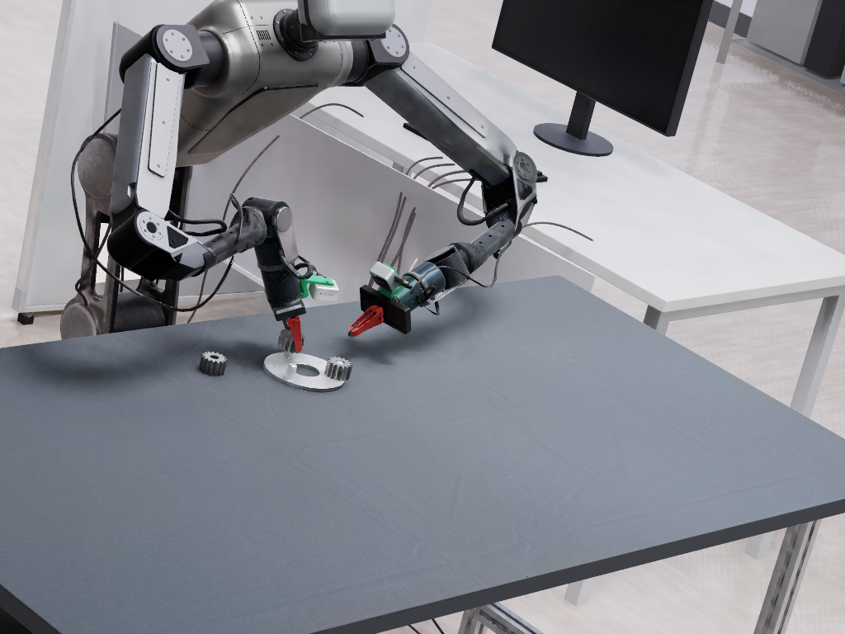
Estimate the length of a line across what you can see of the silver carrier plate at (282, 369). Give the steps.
Actual size ≈ 13.7 cm
Edges: (264, 362), (344, 382)
Apparent size = √((344 - 264)² + (382 - 362)²) = 82 px
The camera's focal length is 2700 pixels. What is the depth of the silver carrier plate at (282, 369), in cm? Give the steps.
Distance = focal length × actual size / apparent size = 2700 × 13.7 / 82 = 451.1 cm
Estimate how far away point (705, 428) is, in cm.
466.3
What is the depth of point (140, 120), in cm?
424.5
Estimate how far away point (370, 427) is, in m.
4.328
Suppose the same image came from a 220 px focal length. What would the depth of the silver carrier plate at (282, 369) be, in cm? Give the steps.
Distance = focal length × actual size / apparent size = 220 × 13.7 / 82 = 36.8 cm
